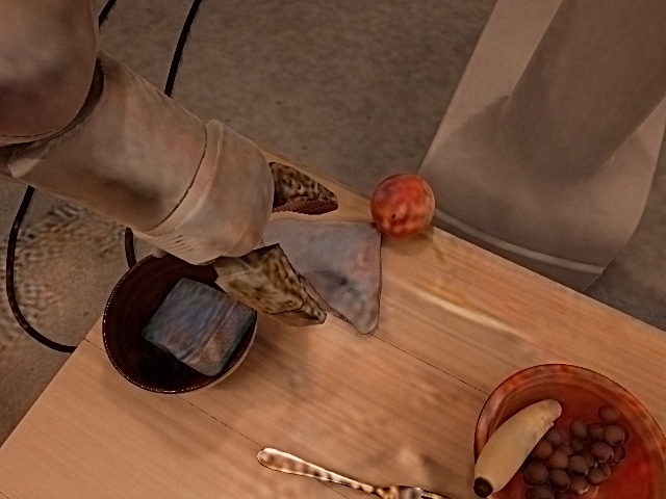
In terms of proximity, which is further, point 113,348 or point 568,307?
point 568,307

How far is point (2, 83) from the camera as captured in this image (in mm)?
191

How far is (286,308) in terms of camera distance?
0.369 meters

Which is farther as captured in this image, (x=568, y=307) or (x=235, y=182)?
(x=568, y=307)

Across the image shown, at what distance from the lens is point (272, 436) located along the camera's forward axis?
0.475 m

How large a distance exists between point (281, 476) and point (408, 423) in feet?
0.436

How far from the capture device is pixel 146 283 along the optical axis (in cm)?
48.9

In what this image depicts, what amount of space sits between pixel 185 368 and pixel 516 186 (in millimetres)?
561

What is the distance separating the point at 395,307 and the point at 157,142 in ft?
1.093

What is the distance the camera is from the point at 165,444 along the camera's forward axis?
47.2 cm

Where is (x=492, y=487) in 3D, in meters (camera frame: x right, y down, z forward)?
(0.117, 0.174, 0.353)

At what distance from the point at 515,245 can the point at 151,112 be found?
28.66 inches

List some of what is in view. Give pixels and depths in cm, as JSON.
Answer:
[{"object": "grey blue sponge", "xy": [197, 323], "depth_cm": 43.4}, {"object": "metal utensil", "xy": [405, 492], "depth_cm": 45.3}, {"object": "dark grapes", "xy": [574, 462], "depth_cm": 41.0}, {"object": "orange red round fruit", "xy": [398, 205], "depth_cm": 50.9}, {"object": "banana", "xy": [538, 420], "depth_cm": 42.5}]

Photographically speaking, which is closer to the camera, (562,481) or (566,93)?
(562,481)

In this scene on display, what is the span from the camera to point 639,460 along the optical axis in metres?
0.425

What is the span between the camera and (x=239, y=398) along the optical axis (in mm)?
490

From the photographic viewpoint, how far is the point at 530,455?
1.519 feet

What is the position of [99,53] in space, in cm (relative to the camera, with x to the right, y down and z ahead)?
(-12.2, -10.2, 25.2)
